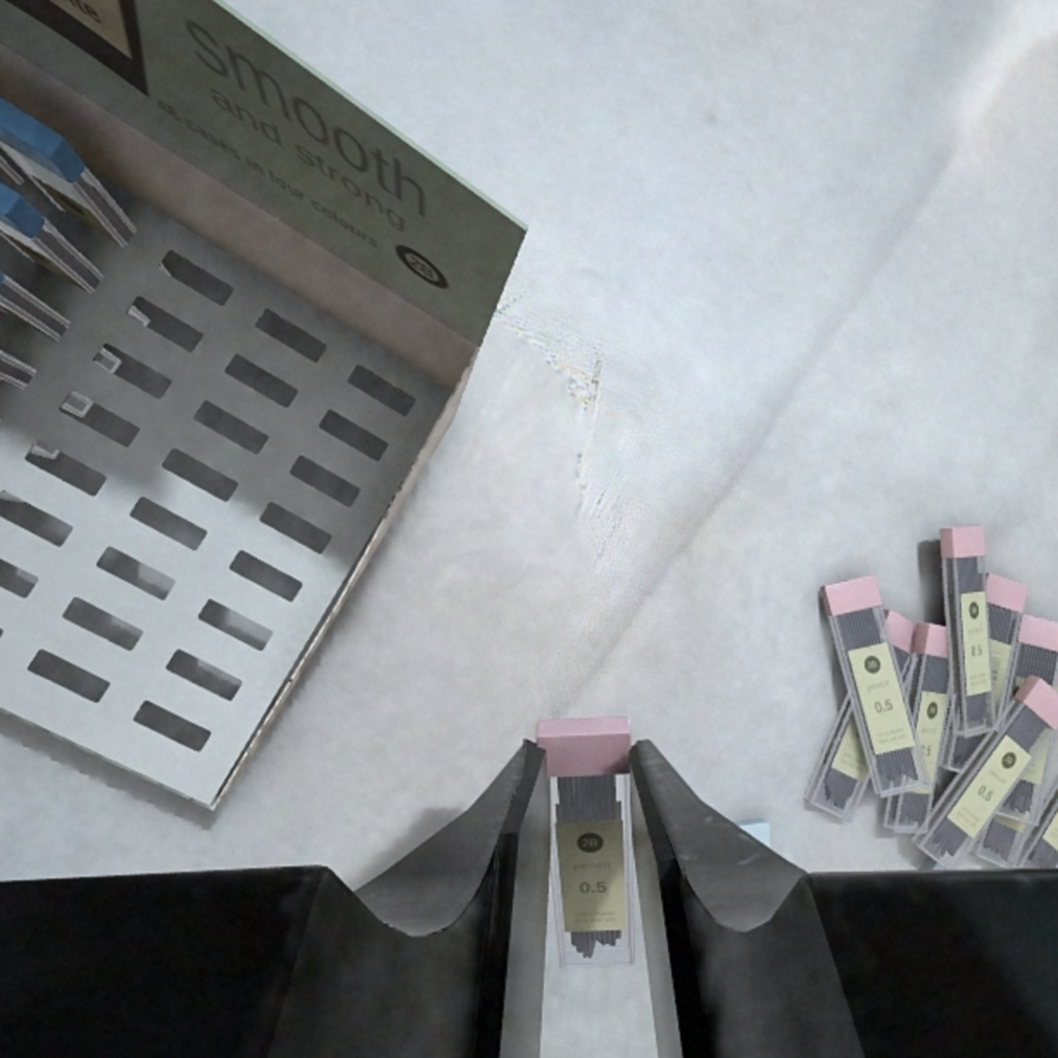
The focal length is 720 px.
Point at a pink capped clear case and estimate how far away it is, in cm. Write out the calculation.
Position in the image: (979, 787)
Edge pixels: (931, 857), (1051, 688)
Size in the image = √((1051 - 931)² + (857 - 688)²) = 207 px
Actual size ≈ 7.3 cm
Depth = focal length · actual size / size in the image = 720 · 7.3 / 207 = 25.4 cm
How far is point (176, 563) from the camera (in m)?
0.177
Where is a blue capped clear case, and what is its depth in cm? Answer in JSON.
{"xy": [25, 235], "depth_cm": 14.6}
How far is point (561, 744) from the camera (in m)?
0.139
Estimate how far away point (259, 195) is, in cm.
13.7
